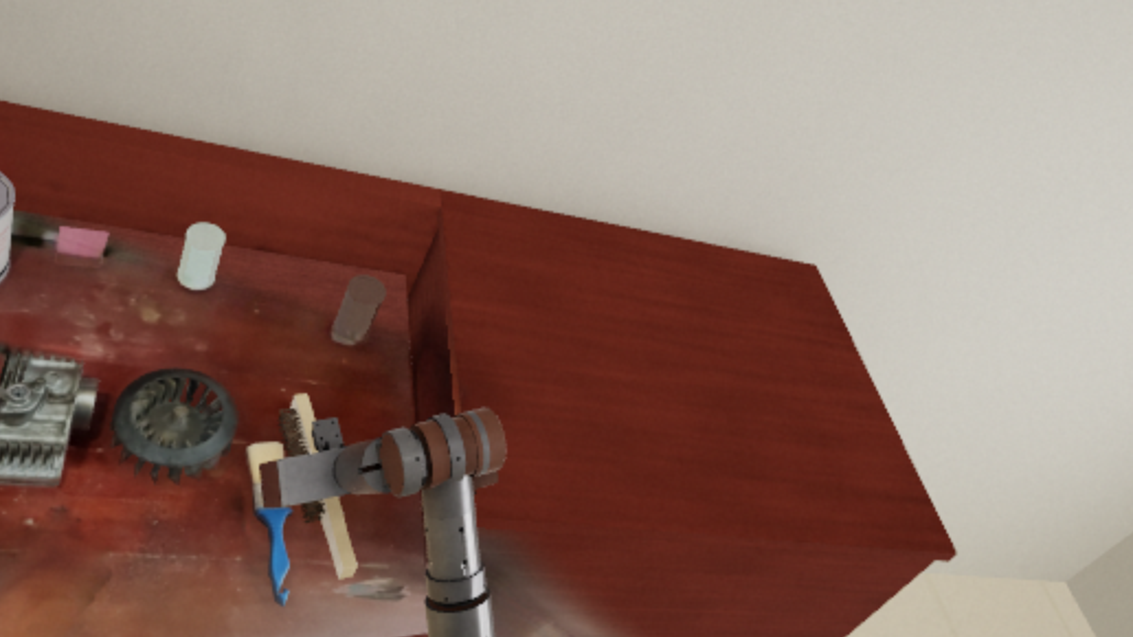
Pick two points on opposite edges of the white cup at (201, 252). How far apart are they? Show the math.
Real size ≈ 9.2 cm
Edges: (192, 289), (209, 224)
Size in pixels = √((209 - 192)² + (289 - 224)²) = 67 px
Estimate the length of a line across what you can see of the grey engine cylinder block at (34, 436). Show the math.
Real size ≈ 13.5 cm
Edges: (25, 485), (51, 355)
Size in pixels = √((51 - 25)² + (485 - 355)²) = 133 px
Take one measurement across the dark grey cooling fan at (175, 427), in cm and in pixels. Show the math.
Real size ≈ 13.3 cm
Edges: (114, 412), (232, 441)
Size in pixels = √((232 - 114)² + (441 - 412)²) = 122 px
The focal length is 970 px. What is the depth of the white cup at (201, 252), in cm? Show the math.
Distance = focal length · real size / size in pixels = 970 · 9.2 / 67 = 133.2 cm
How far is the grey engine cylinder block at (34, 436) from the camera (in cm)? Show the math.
Distance = focal length · real size / size in pixels = 970 · 13.5 / 133 = 98.5 cm
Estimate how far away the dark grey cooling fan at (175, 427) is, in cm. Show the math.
Distance = focal length · real size / size in pixels = 970 · 13.3 / 122 = 105.7 cm
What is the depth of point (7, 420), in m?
0.975
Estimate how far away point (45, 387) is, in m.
1.001
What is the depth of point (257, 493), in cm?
112.1
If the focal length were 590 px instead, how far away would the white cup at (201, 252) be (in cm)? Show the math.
Distance = focal length · real size / size in pixels = 590 · 9.2 / 67 = 81.0 cm
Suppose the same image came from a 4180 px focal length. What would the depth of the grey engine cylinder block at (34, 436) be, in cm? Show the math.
Distance = focal length · real size / size in pixels = 4180 · 13.5 / 133 = 424.3 cm
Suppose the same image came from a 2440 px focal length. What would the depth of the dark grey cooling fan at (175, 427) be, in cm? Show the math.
Distance = focal length · real size / size in pixels = 2440 · 13.3 / 122 = 266.0 cm
